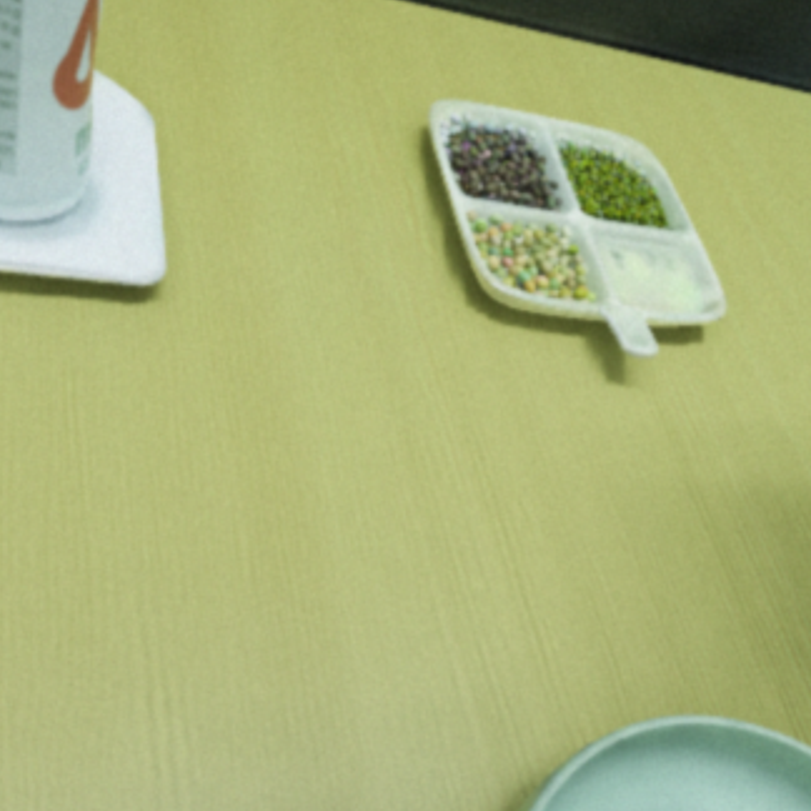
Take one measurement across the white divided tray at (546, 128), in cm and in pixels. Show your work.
Actual size ≈ 17.3 cm
Edges: (440, 169), (720, 283)
Apparent size = √((720 − 440)² + (283 − 169)²) = 302 px
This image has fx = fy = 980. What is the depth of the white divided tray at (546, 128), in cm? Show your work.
Distance = focal length × actual size ÷ apparent size = 980 × 17.3 ÷ 302 = 56.1 cm
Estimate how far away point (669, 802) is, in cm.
36.7
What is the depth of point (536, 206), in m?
0.55
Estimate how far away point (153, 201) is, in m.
0.44
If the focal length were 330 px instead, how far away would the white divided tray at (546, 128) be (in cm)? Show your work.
Distance = focal length × actual size ÷ apparent size = 330 × 17.3 ÷ 302 = 18.9 cm
